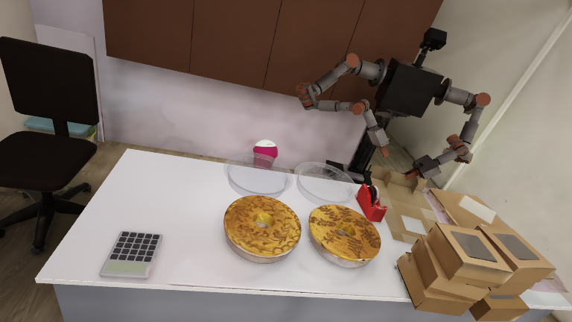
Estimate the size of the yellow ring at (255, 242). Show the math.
Physical size ≈ 26.3 cm
Edges: (224, 216), (300, 235)
Size in the image = √((300 − 224)² + (235 − 216)²) = 78 px
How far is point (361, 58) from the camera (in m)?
2.06
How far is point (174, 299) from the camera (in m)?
0.82
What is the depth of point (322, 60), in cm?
204.1
